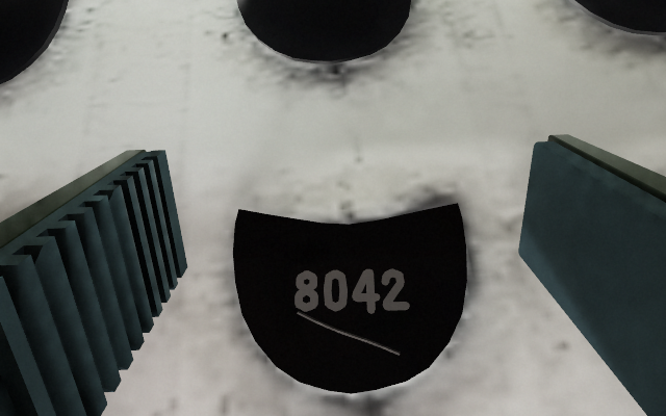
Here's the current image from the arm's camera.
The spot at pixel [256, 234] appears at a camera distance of 10.2 cm.
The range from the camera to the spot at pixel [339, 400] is 9.1 cm.
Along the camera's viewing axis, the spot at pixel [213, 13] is 13.4 cm out.
